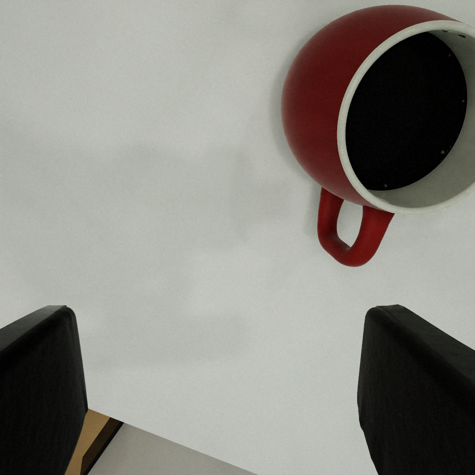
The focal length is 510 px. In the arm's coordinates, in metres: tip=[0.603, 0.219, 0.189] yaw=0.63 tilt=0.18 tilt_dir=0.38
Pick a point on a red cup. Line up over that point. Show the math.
Red cup: at (403, 125)
Going straight down, the gripper lands at: (168, 145)
Gap right in the image ≈ 0.105 m
Gap up in the image ≈ 0.017 m
Image right, in the arm's axes = (cos(yaw), sin(yaw)) = (cos(0.63), sin(0.63)) = (0.808, 0.589)
Image up, in the arm's axes = (-sin(yaw), cos(yaw)) = (-0.589, 0.808)
Move = gap right × image right + gap up × image up = 0.105 × (0.808, 0.589) + 0.017 × (-0.589, 0.808) = (0.075, 0.076) m
New position = tip + move = (0.603, 0.219) + (0.075, 0.076) = (0.678, 0.295) m
Distance to move = √(0.075² + 0.076²) = 0.107 m
Lined up before the move (within 0.02 m)? 0.107 ≥ 0.02, so no
